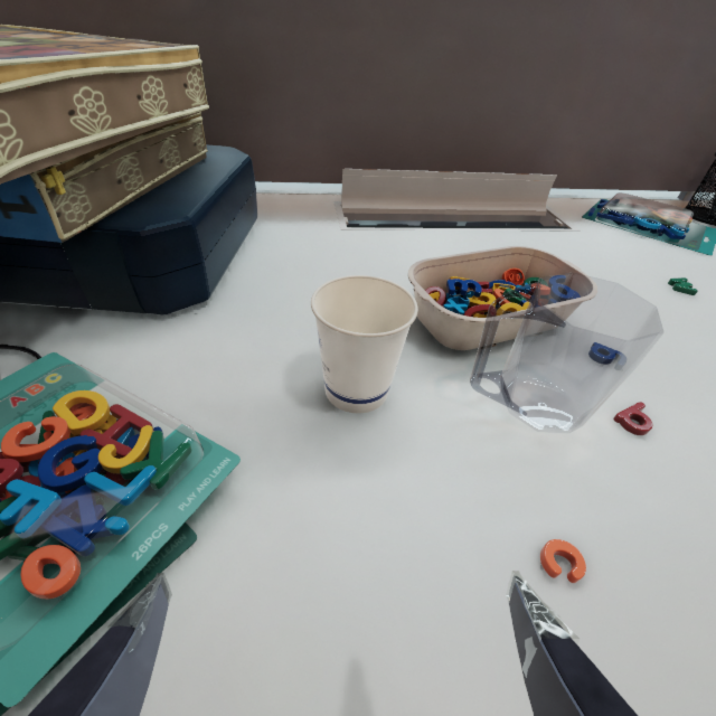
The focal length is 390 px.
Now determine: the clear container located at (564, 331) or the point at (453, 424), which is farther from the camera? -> Probably the point at (453, 424).
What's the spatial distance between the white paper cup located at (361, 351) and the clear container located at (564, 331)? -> Roughly 12.7 centimetres.
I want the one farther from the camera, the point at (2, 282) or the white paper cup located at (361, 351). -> It's the point at (2, 282).
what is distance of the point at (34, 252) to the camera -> Roughly 33.5 centimetres from the viewpoint.
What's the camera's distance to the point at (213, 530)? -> I'd estimate 23.2 centimetres.
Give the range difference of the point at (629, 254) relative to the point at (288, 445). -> My estimate is 28.2 centimetres.
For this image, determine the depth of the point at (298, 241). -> I'd say 52.4 centimetres.
